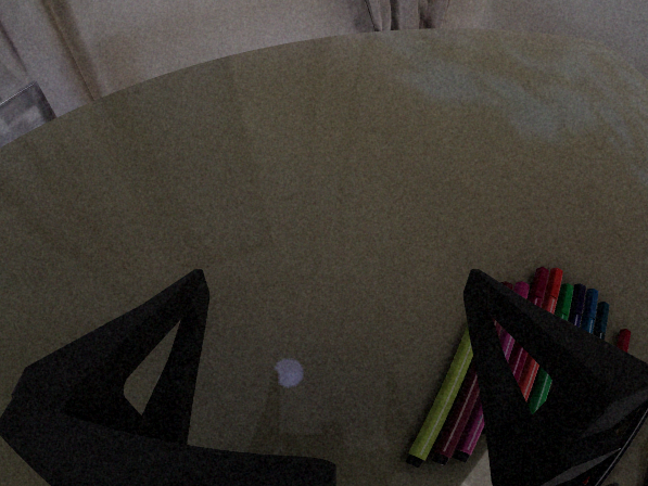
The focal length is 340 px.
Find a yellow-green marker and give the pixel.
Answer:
[414,456]

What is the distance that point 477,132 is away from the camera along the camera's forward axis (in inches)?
12.21

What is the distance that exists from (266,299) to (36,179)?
1.068 ft

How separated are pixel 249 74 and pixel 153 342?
0.369 metres

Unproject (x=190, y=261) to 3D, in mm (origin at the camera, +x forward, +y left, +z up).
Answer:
(238, 98, -14)

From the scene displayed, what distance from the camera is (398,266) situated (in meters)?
0.234

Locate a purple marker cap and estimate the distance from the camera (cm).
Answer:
(577, 292), 20.6 cm

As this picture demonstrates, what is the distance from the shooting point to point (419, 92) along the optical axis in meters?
0.345

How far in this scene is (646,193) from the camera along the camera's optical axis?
0.896 ft

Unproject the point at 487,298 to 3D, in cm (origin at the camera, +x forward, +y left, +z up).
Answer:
(10.4, -5.4, -1.9)

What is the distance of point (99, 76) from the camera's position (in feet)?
2.972

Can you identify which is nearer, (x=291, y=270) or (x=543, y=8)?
(x=291, y=270)

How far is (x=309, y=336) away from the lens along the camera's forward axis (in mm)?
209

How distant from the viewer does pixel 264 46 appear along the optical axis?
106.3cm

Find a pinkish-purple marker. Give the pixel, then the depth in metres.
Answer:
[466, 439], 0.163 metres

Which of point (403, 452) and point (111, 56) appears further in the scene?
point (111, 56)

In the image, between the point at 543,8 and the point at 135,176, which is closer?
the point at 135,176

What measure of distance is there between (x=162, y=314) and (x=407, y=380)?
15.5 cm

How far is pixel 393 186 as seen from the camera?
27.2 cm

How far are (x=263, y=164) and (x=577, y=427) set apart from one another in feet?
0.919

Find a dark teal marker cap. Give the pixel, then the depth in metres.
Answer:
(601, 318), 0.194 metres
